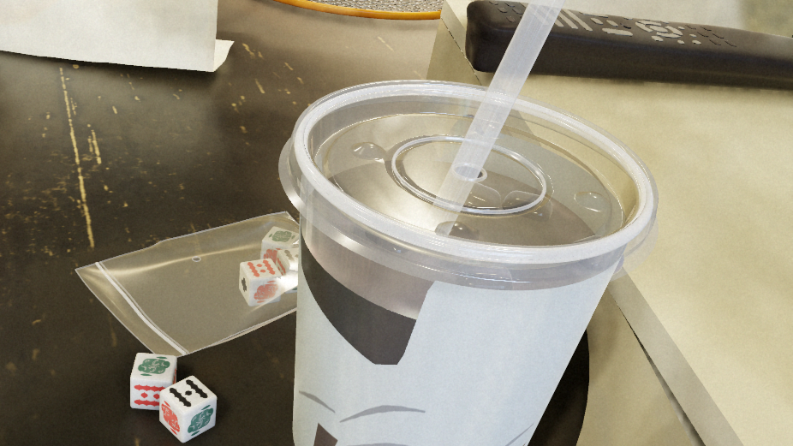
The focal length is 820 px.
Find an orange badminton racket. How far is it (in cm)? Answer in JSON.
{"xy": [388, 15], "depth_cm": 78.0}
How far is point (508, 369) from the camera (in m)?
0.19
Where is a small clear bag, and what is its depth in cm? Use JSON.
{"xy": [161, 283], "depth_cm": 37.4}
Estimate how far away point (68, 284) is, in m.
0.38
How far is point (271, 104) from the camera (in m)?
0.59
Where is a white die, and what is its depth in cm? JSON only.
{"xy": [192, 416], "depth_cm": 30.7}
